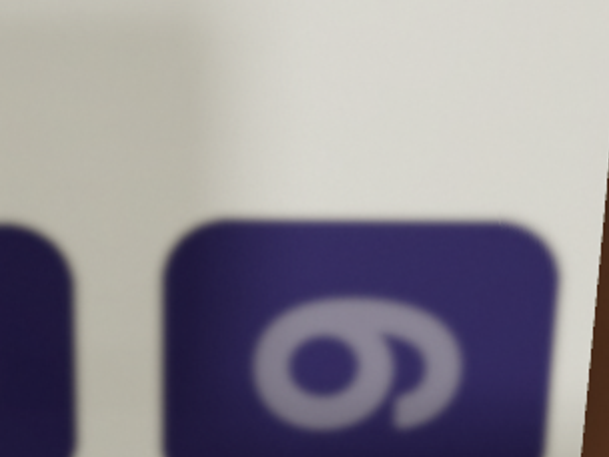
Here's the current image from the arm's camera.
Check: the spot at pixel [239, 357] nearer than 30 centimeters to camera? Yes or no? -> yes
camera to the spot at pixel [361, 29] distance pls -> 11.3 centimeters.
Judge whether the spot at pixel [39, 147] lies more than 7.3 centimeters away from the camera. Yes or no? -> yes
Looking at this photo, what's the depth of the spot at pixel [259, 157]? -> Roughly 11.5 centimeters.
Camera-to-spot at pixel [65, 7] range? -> 11.1 centimeters or so.
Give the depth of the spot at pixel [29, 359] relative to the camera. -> 11.9 centimeters, roughly.
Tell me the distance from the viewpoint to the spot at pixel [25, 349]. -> The depth is 11.9 centimeters.
